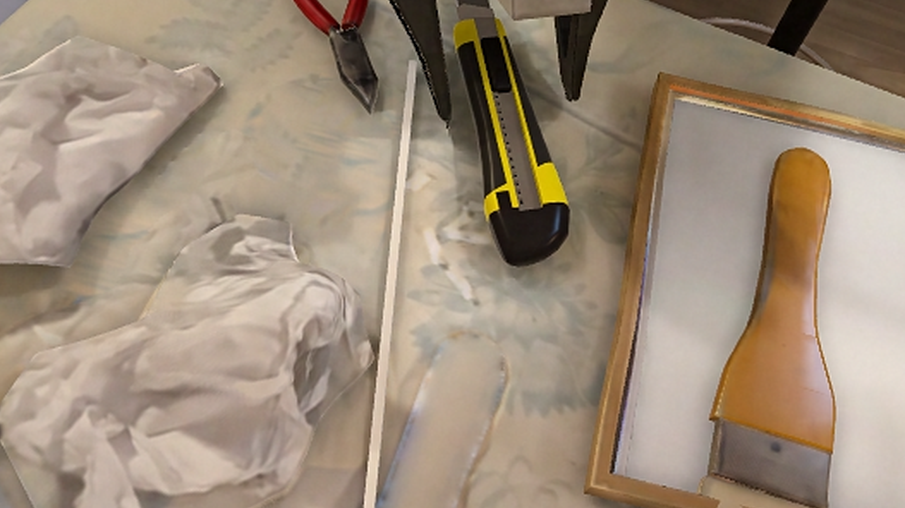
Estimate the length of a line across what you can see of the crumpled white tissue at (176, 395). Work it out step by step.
True size: about 8.5 cm
Opposite edges: (125, 326), (257, 505)
Size in the image = sqrt((257 - 125)^2 + (505 - 326)^2) = 222 px
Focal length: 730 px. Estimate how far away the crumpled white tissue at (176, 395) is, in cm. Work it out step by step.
Depth = focal length * true size / size in the image = 730 * 8.5 / 222 = 28.0 cm
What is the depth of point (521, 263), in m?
0.318
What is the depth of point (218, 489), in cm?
26.6
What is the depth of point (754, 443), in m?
0.285
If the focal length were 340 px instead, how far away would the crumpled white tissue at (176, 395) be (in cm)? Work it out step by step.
Depth = focal length * true size / size in the image = 340 * 8.5 / 222 = 13.0 cm
